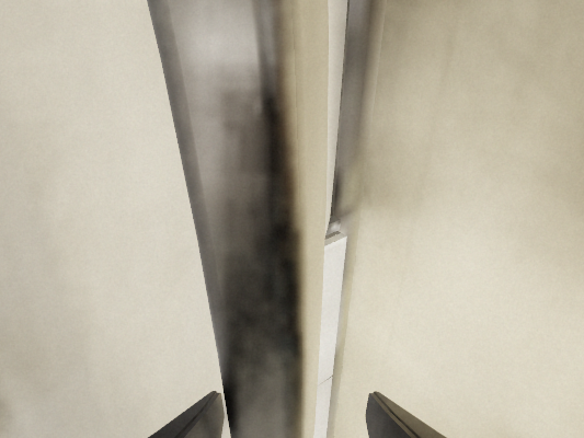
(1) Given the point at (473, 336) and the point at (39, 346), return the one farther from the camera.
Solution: the point at (473, 336)
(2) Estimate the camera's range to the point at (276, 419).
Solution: 8 centimeters
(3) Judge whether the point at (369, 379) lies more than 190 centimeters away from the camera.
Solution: no
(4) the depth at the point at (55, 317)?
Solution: 9 centimeters
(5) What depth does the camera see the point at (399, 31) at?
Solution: 67 centimeters
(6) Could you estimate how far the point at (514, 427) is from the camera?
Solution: 73 centimeters
